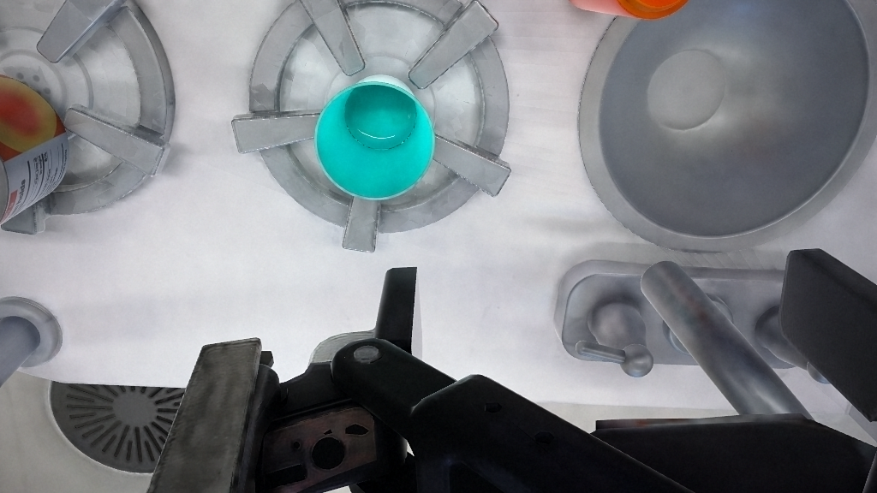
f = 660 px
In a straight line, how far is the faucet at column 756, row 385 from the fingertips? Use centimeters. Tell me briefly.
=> Distance is 10.3 cm.
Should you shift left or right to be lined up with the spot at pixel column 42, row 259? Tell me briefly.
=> Looks like left.
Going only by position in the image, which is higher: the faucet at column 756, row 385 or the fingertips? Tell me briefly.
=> In the image, the fingertips appear higher than the faucet at column 756, row 385.
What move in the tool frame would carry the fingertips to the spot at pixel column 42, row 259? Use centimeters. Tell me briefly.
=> You'd move 25.8 cm left, 7.1 cm down and 18.1 cm forward.
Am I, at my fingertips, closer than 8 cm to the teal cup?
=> No
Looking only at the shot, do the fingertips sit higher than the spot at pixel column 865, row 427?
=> Yes.
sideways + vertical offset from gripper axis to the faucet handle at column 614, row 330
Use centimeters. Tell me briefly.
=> Move the gripper 5.5 cm right and 10.0 cm down.
